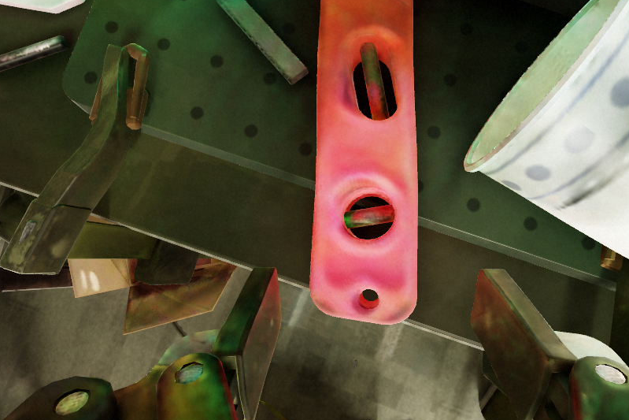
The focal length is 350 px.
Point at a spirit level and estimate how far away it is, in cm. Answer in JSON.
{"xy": [384, 17], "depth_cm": 13.9}
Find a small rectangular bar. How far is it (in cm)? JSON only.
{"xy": [260, 31], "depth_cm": 15.3}
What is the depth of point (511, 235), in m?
0.149
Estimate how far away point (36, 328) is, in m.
0.911
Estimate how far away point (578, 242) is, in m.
0.149
